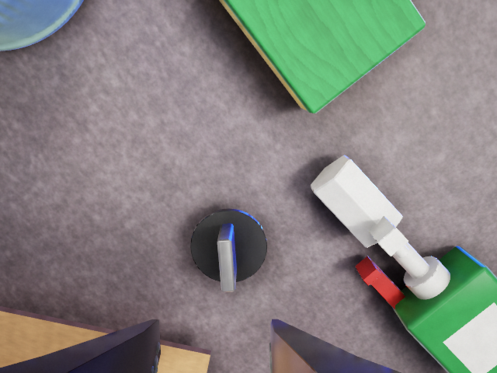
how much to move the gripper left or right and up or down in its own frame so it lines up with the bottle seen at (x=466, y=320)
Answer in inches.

3.6 to the right; 0.9 down

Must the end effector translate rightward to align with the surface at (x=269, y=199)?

yes

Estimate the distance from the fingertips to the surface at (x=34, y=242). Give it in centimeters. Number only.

10.8

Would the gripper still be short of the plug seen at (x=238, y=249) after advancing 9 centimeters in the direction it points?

no

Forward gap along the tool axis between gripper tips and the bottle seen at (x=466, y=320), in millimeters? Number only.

46

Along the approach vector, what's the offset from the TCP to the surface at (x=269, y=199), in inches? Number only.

2.8

